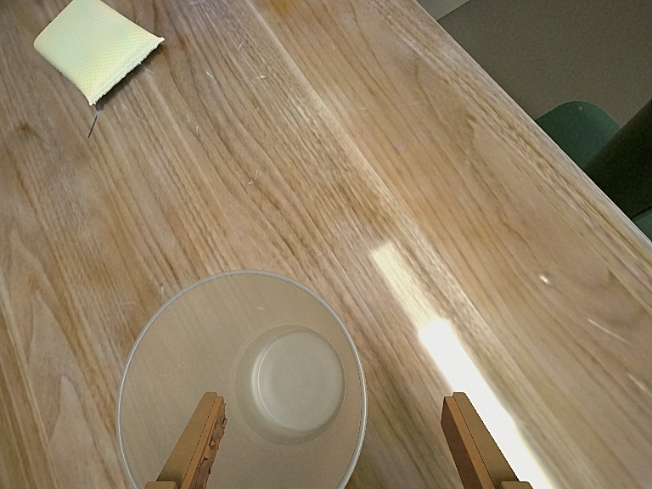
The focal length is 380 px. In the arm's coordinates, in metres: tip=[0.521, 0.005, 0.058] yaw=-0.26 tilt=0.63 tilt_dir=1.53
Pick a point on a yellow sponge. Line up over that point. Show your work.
Yellow sponge: at (103, 33)
Going straight down, the gripper lands at: (349, 395)
Gap right in the picture ≈ -0.205 m
Gap up in the picture ≈ 0.277 m
Picture right, in the arm's axes = (cos(yaw), sin(yaw)) = (cos(-0.26), sin(-0.26)) = (0.966, -0.257)
Picture up, in the arm's axes = (-sin(yaw), cos(yaw)) = (0.257, 0.966)
Move = gap right × picture right + gap up × picture up = -0.205 × (0.966, -0.257) + 0.277 × (0.257, 0.966) = (-0.127, 0.320) m
Goal = tip + move = (0.521, 0.005) + (-0.127, 0.320) = (0.394, 0.325) m
Distance to move = √((-0.127)² + 0.320²) = 0.344 m
Lined up before moving (within 0.02 m)? 0.344 ≥ 0.02, so no
